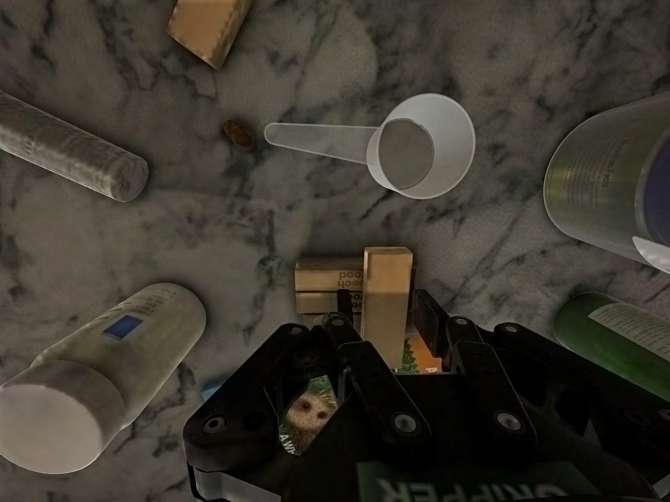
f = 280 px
camera depth of the small clear measuring cup at pixel (x=428, y=151): 18 cm.
the wooden block at pixel (x=314, y=271) camera range: 17 cm.
the white tube at pixel (x=75, y=153) z-depth: 15 cm.
the spot at pixel (x=416, y=282) depth: 20 cm.
distance camera to the spot at pixel (x=567, y=19): 16 cm.
the spot at pixel (x=624, y=424) distance from lens: 7 cm.
depth at the spot at pixel (x=150, y=332): 15 cm.
range the small clear measuring cup at pixel (x=428, y=151) to the wooden block at pixel (x=314, y=271): 10 cm.
